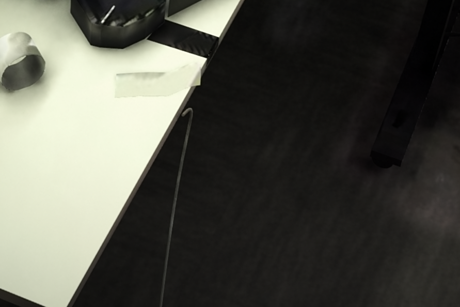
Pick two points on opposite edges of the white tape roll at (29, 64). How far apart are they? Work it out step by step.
Physical size ≈ 8.9 cm
Edge pixels: (22, 32), (22, 88)
Size in the image = 88 - 32 = 56 px
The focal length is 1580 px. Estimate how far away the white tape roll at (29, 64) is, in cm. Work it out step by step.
Depth = focal length × physical size / size in the image = 1580 × 8.9 / 56 = 251.1 cm
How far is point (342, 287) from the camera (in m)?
3.174
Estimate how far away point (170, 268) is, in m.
3.157
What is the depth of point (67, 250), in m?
2.245
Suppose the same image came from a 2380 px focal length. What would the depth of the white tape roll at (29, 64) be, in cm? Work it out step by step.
Depth = focal length × physical size / size in the image = 2380 × 8.9 / 56 = 378.2 cm
